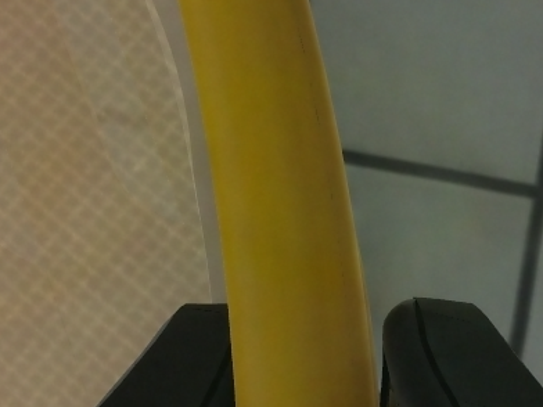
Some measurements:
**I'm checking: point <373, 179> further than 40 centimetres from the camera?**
No

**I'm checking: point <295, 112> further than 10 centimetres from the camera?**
No

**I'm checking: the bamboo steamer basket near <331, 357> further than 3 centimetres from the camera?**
Yes

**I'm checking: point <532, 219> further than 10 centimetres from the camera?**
Yes

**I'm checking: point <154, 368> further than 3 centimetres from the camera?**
Yes

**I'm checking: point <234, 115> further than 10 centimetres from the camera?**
No

